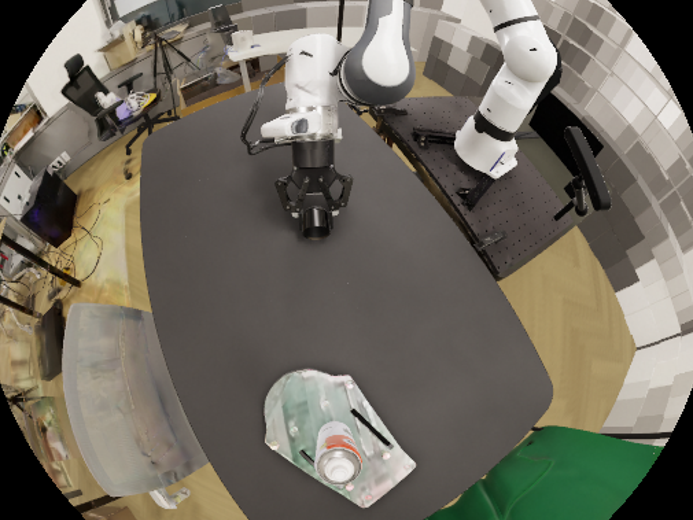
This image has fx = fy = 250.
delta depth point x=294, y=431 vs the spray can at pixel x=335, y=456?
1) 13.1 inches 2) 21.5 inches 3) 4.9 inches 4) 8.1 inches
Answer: 3)
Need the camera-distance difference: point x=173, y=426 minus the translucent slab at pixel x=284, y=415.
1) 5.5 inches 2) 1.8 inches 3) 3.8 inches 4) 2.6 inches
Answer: 1)
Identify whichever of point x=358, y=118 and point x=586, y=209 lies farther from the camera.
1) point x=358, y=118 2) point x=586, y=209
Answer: 1)
